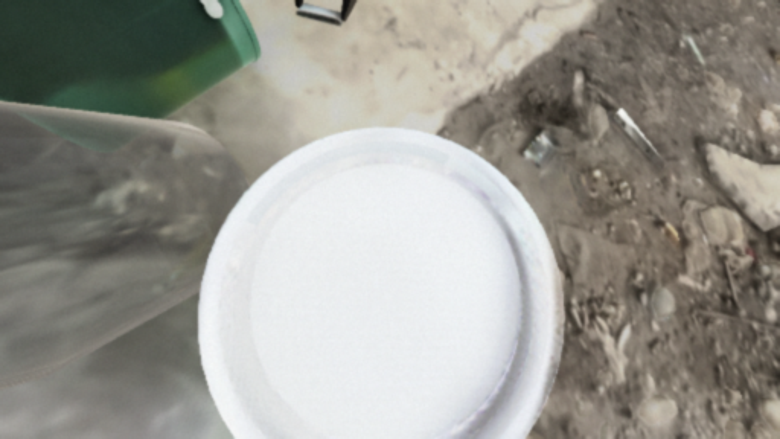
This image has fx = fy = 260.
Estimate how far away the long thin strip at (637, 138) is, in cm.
44.9
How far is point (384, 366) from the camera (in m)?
0.148
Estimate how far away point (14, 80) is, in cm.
19.8
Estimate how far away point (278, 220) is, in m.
0.162
